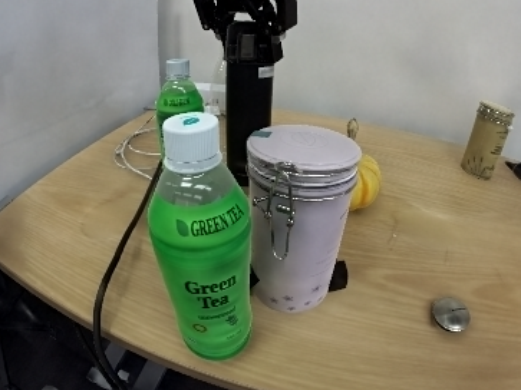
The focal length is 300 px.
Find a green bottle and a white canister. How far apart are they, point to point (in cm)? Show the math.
Green bottle: at (205, 306), depth ~ 18.2 cm
White canister: at (319, 168), depth ~ 19.5 cm
Difference across the image ~ 11.8 cm
Depth difference = 19.5 - 18.2 = 1.3 cm
Distance = sqrt(difference across the image**2 + depth difference**2) = sqrt(11.8**2 + 1.3**2) = 11.9 cm
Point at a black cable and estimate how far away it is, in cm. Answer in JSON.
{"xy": [96, 308], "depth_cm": 23.9}
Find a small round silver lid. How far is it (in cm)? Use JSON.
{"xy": [447, 310], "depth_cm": 27.7}
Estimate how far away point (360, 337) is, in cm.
26.7
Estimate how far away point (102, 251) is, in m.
0.33
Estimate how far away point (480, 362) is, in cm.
23.2
